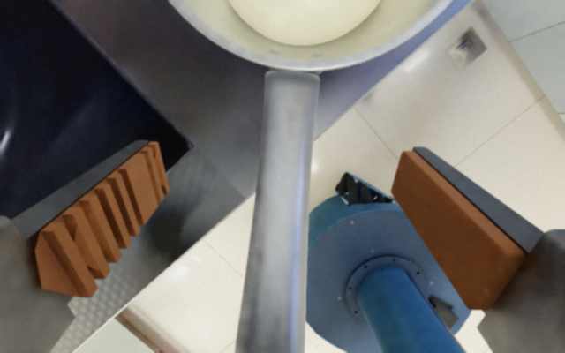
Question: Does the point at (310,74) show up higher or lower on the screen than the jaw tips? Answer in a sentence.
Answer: The point at (310,74) is higher in the camera image.

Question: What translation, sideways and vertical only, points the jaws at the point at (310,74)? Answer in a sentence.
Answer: The move is 15 mm to the right and 15 mm up.

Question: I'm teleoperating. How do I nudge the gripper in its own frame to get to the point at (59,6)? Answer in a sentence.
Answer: The fingertips need to go 165 mm to the left, 52 mm up and 156 mm forward.

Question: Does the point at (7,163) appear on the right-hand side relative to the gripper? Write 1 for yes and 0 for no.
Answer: 0

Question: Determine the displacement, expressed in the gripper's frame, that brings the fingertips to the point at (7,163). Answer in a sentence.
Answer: Using the gripper's own axes, the move from the fingertips to the point at (7,163) is 230 mm to the left, 60 mm down and 119 mm forward.

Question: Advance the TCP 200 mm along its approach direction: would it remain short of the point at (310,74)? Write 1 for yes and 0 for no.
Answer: 0

